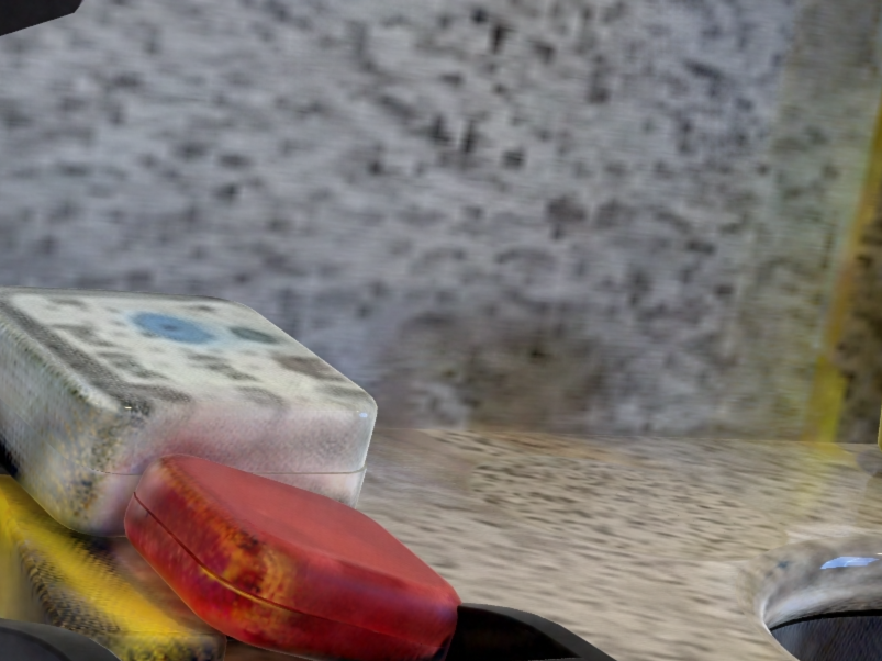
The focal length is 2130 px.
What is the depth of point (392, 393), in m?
0.560
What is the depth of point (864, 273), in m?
0.623
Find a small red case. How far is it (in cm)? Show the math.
Position in the image: (287, 577)
Edges: (124, 519), (456, 622)
Apparent size = sqrt((456 - 124)**2 + (622 - 519)**2) = 348 px
Actual size ~ 5.7 cm
Distance from the camera = focal length * actual size / apparent size = 2130 * 5.7 / 348 = 34.9 cm
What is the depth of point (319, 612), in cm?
33.1
